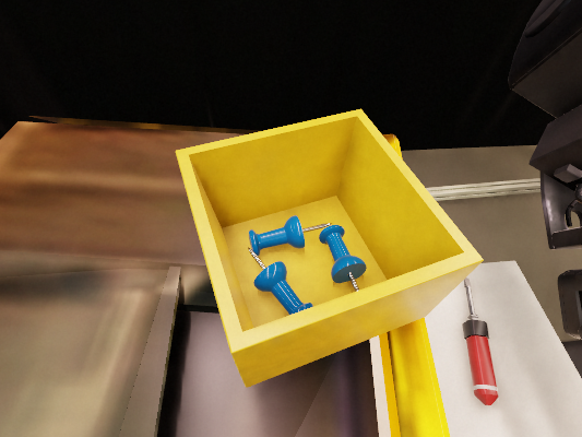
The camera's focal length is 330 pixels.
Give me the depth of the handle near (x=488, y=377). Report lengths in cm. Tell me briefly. Close to 35.1 centimetres.
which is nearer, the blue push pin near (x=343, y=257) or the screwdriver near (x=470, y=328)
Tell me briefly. the blue push pin
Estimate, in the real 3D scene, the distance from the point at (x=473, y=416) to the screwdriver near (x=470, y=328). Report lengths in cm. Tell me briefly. It comes to 9.2 centimetres.
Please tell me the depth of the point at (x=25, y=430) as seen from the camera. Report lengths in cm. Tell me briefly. Somewhere near 6.9 centimetres.
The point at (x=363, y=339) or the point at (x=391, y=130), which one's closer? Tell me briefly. It's the point at (x=363, y=339).
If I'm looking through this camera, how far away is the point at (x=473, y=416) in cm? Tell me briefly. Close to 34.6 centimetres.
